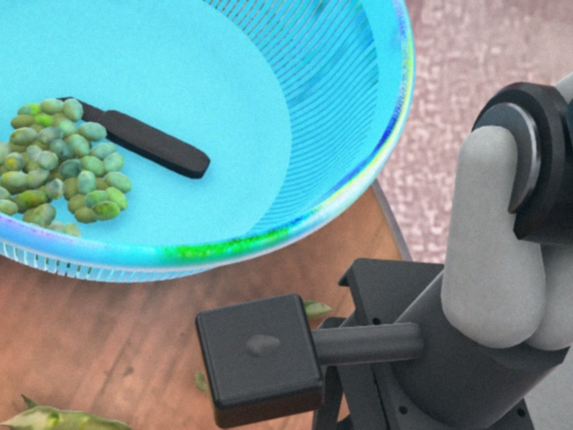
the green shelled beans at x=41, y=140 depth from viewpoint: 795 mm.
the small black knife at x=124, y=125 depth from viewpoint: 813 mm.
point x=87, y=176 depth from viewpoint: 788 mm.
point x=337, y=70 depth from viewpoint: 825 mm.
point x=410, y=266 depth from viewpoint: 673 mm.
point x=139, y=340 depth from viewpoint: 756 mm.
